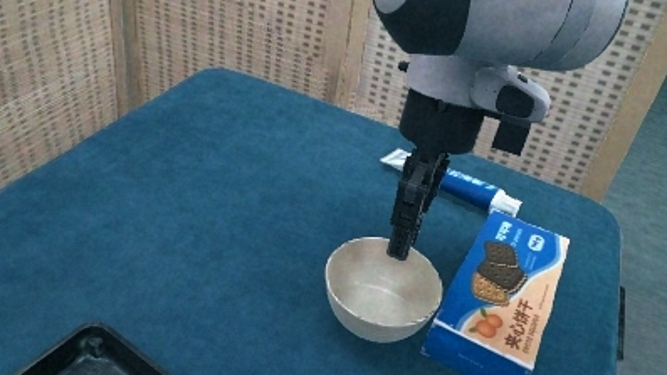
viewer distance to the spot at pixel x=395, y=298 (inches):
23.7
the cream bowl at x=388, y=290 distance from lens (inches):
24.0
the spot at pixel x=328, y=98 depth estimate (inches):
42.0
straight-line distance the cream bowl at x=388, y=290 to the spot at pixel x=328, y=98 (inches):
21.4
the spot at pixel x=603, y=2 distance to camera (inches):
14.5
the spot at pixel x=415, y=113 depth from viewpoint (inches):
20.0
camera depth of the spot at pixel x=405, y=290 (inches):
23.8
